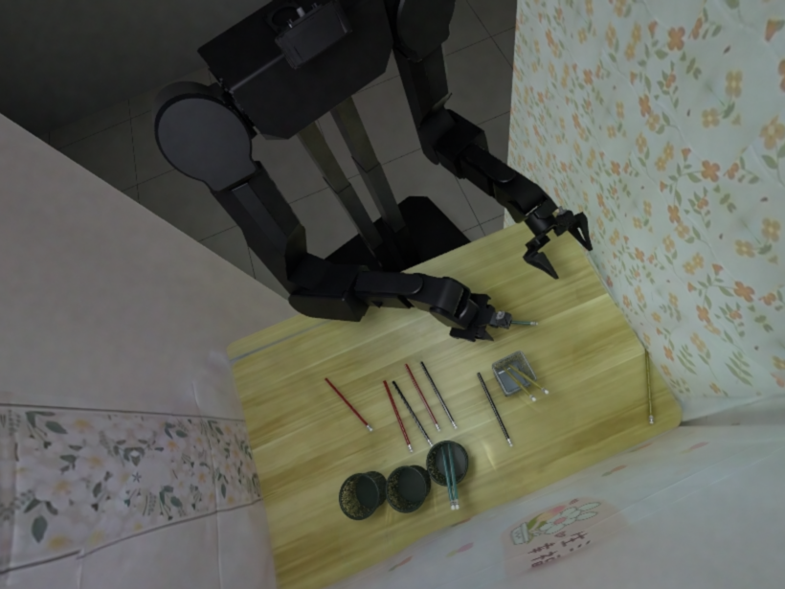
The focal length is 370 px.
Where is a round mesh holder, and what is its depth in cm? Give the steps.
Pixel: (369, 486)
Endpoints: (343, 512), (381, 474)
Span in pixels = √((381 - 343)² + (512 - 474)²) = 54 px
Real span ≈ 11.6 cm
Depth = focal length · real span / span in pixels = 370 · 11.6 / 54 = 79.5 cm
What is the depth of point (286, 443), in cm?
91.8
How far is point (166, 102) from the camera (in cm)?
48.9
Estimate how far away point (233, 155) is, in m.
0.557
